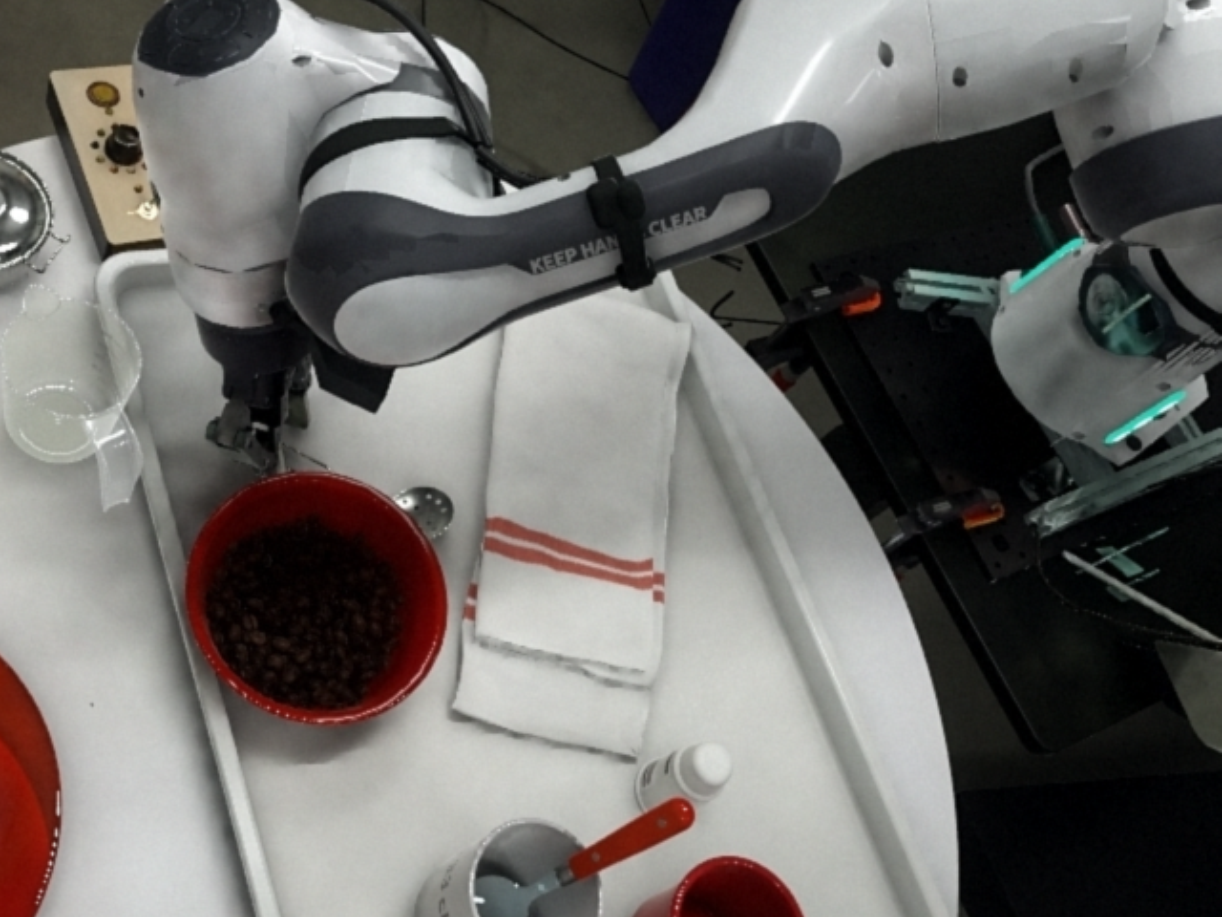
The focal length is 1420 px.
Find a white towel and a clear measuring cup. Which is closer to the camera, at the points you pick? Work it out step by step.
White towel: pixel (604, 507), depth ~ 102.0 cm
Clear measuring cup: pixel (92, 371), depth ~ 92.3 cm
Depths: 92.3 < 102.0
Answer: clear measuring cup
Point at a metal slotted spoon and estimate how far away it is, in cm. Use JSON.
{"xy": [405, 507], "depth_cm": 97.2}
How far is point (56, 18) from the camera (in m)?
1.995
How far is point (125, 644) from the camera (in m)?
0.869
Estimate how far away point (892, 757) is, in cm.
103.1
